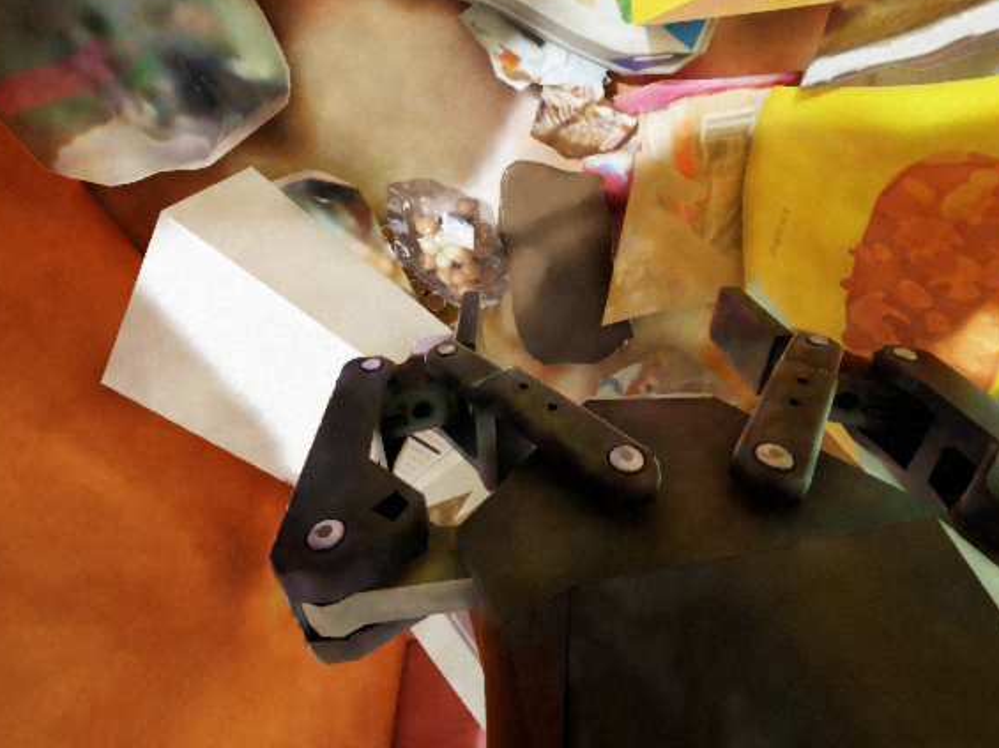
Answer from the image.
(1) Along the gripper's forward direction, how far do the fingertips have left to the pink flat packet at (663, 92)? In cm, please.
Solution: 7.9 cm
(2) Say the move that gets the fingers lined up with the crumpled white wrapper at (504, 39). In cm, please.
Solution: Left by 3.4 cm, up by 9.0 cm
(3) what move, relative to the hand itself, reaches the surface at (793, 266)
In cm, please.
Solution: Right by 9.0 cm, up by 0.6 cm, forward by 1.9 cm
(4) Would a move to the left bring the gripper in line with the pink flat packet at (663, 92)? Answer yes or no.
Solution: No
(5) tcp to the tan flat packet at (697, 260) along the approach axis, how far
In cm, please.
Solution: 6.7 cm
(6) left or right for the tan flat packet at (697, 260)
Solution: Right
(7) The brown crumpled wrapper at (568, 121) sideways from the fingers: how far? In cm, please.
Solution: Left by 0.6 cm
